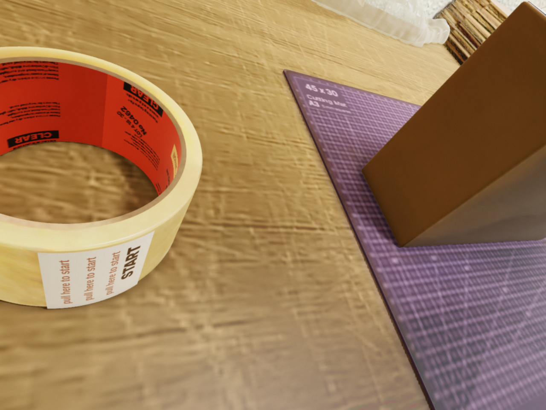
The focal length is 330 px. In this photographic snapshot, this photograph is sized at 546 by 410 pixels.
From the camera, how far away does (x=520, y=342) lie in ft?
0.741

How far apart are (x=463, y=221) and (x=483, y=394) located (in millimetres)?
100

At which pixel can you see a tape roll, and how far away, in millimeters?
(85, 260), 101 millimeters

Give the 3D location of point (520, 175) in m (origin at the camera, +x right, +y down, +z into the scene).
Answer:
(0.133, -0.016, 0.179)

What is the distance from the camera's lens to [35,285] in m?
0.108

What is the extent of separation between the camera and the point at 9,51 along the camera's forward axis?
0.126 m

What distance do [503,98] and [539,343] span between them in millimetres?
178

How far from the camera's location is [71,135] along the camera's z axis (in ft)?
0.541

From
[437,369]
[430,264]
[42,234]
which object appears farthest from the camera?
[430,264]

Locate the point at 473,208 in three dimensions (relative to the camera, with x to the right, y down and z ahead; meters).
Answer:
(0.121, 0.002, 0.201)

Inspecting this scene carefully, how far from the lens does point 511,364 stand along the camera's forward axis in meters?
0.209

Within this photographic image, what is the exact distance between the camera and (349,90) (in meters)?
0.340

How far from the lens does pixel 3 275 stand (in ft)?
0.335

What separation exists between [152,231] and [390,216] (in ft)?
0.572

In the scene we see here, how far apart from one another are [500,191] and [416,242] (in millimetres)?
59

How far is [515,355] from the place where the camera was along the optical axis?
0.216m

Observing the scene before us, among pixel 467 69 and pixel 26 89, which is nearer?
pixel 26 89

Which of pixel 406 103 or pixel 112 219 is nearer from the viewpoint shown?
pixel 112 219
